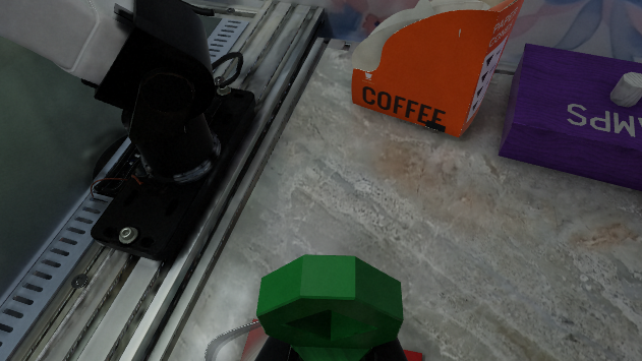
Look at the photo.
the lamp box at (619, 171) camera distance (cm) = 34.5
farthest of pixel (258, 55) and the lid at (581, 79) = pixel (258, 55)
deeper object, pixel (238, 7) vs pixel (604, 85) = pixel (238, 7)
